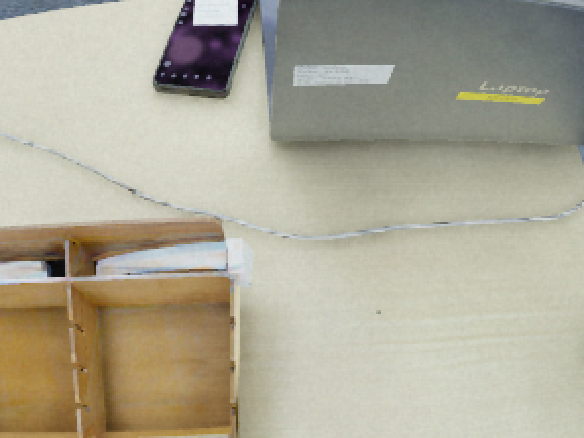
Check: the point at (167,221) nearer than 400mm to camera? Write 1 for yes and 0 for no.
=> 1
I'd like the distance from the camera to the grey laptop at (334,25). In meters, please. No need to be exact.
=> 0.29m
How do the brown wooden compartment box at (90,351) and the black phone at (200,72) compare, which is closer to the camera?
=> the brown wooden compartment box
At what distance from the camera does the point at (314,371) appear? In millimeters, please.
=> 401mm
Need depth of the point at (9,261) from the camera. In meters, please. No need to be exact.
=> 0.32m
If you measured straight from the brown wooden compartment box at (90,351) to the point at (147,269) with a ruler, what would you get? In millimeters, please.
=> 71mm
